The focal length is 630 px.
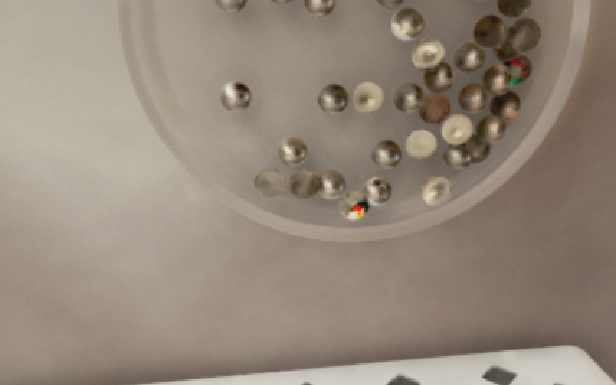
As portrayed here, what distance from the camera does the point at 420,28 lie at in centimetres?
13.4

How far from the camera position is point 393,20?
0.135 meters

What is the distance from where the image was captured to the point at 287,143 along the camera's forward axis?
0.142 metres

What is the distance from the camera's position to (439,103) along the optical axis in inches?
5.46

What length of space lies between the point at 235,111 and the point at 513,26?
6.2cm

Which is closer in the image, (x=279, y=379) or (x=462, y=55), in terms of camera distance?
(x=462, y=55)

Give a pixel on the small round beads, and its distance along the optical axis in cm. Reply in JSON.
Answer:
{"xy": [497, 81], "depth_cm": 13.6}

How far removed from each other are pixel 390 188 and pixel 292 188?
0.023 metres

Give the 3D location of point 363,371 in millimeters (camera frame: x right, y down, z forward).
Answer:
(14, 45, 160)

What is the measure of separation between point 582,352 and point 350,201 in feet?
0.238

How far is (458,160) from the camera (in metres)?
0.143

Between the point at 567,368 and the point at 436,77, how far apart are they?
7.7 centimetres

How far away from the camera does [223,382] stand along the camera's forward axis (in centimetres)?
16.1

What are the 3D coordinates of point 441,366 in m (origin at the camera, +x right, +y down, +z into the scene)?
(0.033, 0.044, 0.158)

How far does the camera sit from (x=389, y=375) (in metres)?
0.157

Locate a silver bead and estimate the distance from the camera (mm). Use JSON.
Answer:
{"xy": [387, 150], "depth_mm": 142}

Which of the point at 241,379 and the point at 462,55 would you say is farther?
the point at 241,379

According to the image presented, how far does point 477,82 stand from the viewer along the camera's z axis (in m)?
0.140
